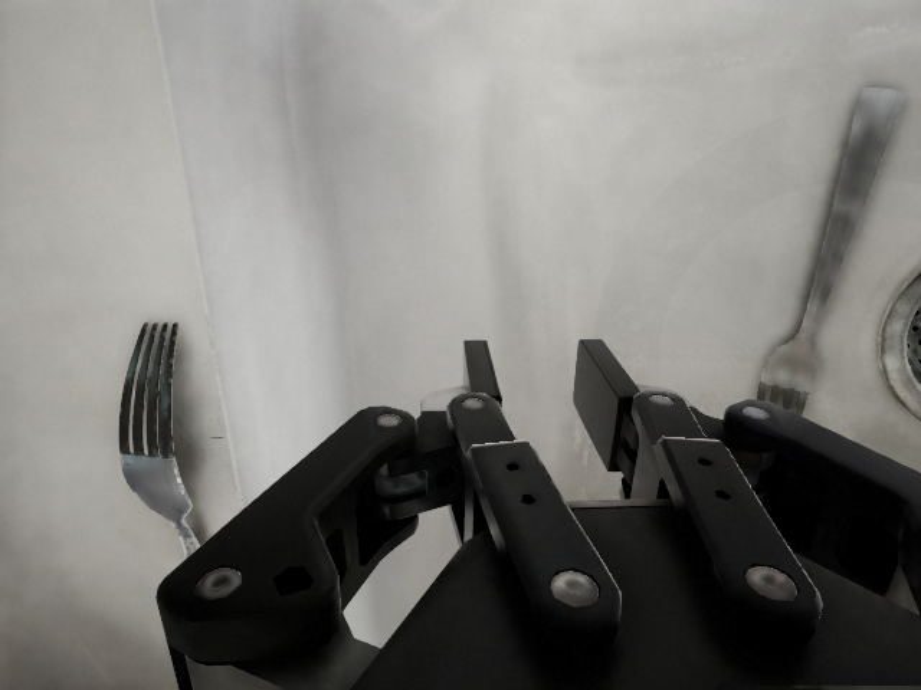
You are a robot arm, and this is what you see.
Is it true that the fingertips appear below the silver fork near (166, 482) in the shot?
nope
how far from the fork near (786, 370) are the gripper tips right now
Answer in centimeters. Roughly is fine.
about 22 cm
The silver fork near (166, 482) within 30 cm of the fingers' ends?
yep
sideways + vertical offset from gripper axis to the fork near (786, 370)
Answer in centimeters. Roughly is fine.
right 17 cm / down 6 cm
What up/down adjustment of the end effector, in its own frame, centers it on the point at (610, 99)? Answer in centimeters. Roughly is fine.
up 8 cm
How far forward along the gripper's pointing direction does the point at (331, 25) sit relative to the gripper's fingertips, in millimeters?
about 53 mm
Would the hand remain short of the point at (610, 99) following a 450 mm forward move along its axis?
nope
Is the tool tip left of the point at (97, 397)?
nope
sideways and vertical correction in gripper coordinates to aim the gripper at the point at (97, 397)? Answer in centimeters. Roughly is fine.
left 16 cm / down 4 cm
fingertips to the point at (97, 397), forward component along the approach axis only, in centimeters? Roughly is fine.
about 6 cm
